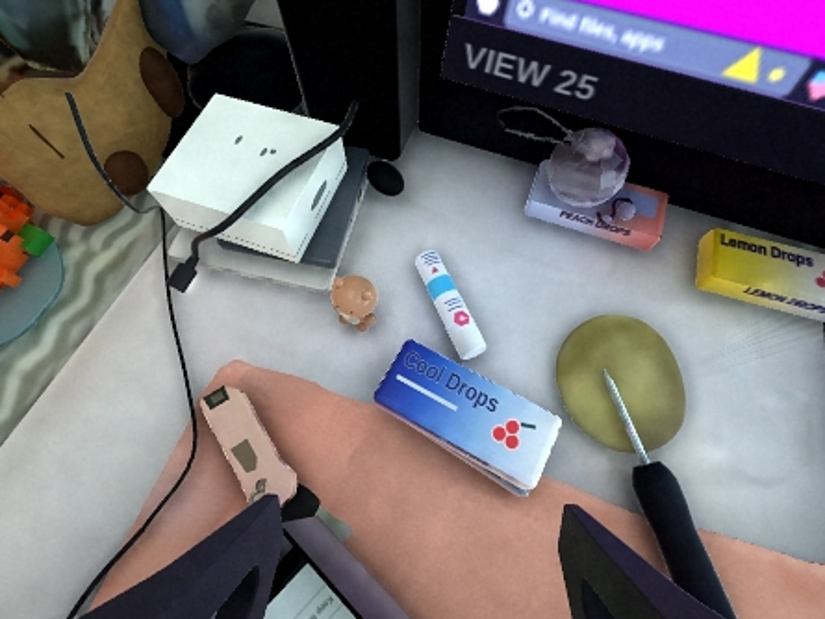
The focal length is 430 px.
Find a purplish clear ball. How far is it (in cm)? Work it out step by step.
Location: (607, 160)
Opposite edges: (573, 153), (614, 194)
Apparent size = √((614 − 573)² + (194 − 153)²) = 58 px
Actual size ≈ 3.5 cm
Depth = focal length × actual size / apparent size = 430 × 3.5 / 58 = 25.9 cm
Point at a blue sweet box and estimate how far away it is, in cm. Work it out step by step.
Location: (423, 377)
Opposite edges: (387, 370), (548, 457)
Apparent size = √((548 − 387)² + (457 − 370)²) = 183 px
Actual size ≈ 8.7 cm
Depth = focal length × actual size / apparent size = 430 × 8.7 / 183 = 20.4 cm
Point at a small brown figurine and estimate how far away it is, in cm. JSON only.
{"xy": [349, 304], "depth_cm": 23.1}
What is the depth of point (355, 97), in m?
0.27
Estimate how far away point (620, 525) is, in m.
0.22
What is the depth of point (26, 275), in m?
0.28
